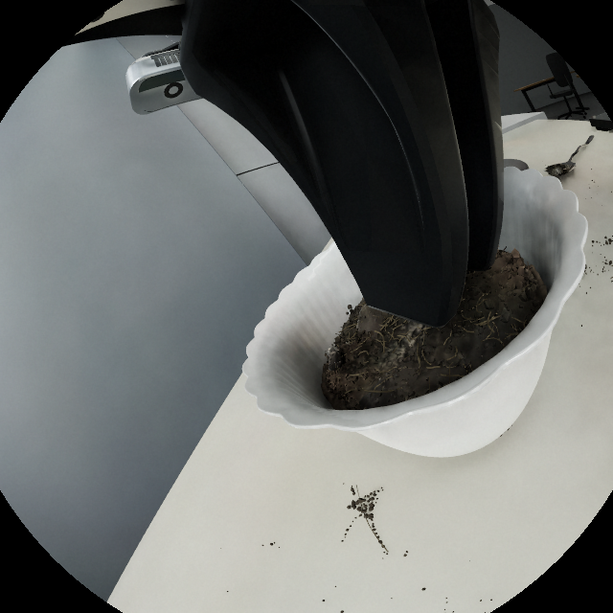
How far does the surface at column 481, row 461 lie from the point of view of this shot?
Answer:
Maybe 0.070 m.
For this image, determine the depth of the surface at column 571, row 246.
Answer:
0.025 m or so.
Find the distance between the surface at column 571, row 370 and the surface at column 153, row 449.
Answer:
Approximately 0.655 m.
